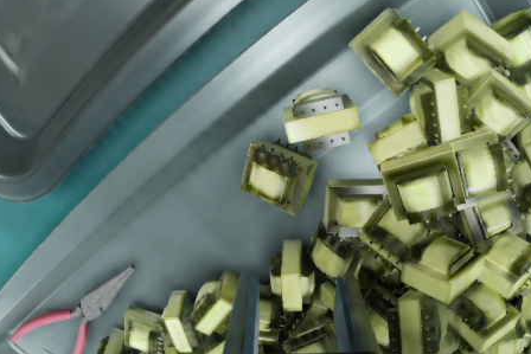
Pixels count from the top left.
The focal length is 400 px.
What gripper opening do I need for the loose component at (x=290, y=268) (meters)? 0.018 meters, roughly.
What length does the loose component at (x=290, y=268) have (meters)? Roughly 0.031 meters at its longest.
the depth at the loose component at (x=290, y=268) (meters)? 0.156 meters or so.
